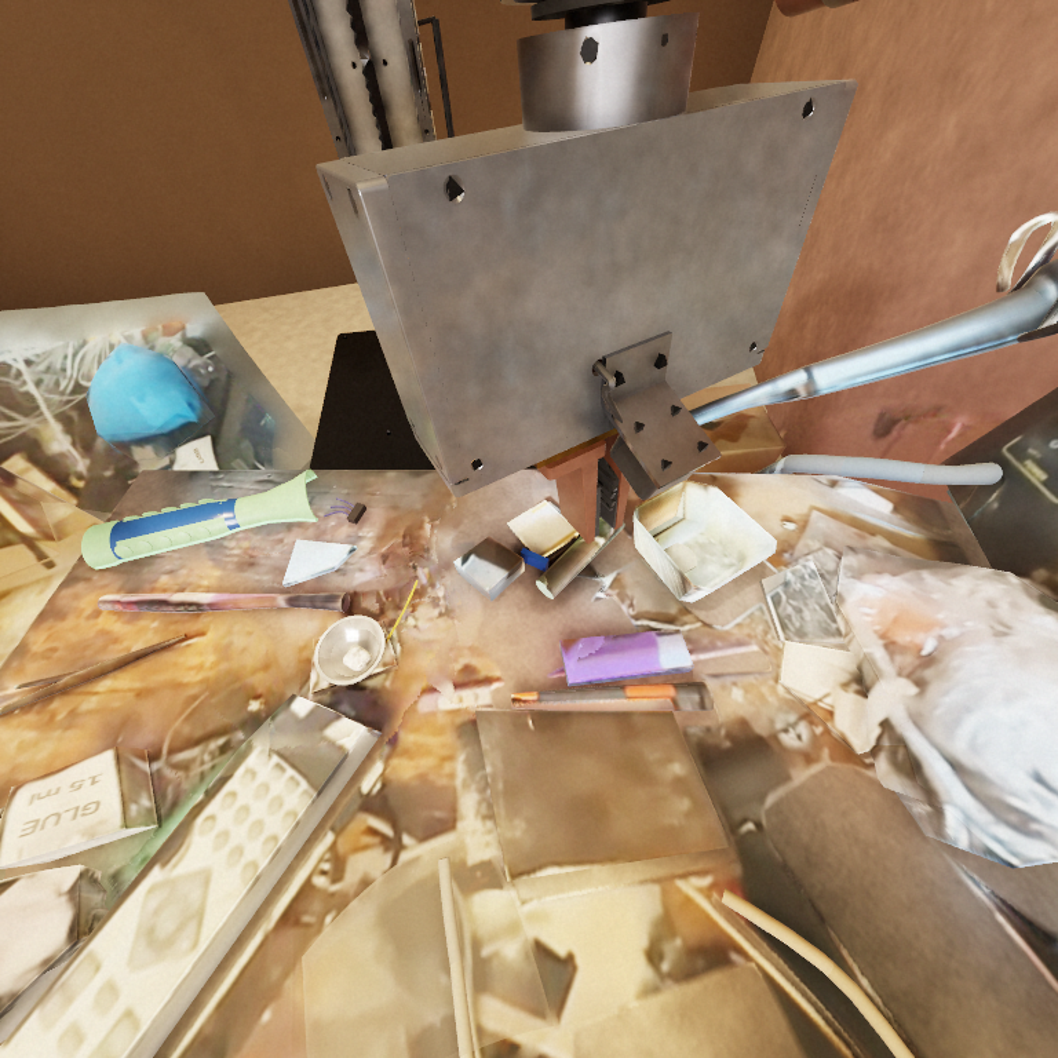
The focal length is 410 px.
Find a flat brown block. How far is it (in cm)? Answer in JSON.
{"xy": [630, 763], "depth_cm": 19.2}
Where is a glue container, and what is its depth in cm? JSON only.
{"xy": [102, 801], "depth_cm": 18.4}
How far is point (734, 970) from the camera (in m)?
0.164
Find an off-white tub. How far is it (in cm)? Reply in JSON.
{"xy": [718, 547], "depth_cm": 26.2}
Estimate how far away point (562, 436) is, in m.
0.144
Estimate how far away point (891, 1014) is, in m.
0.156
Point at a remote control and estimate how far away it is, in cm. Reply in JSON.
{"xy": [223, 891], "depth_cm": 16.2}
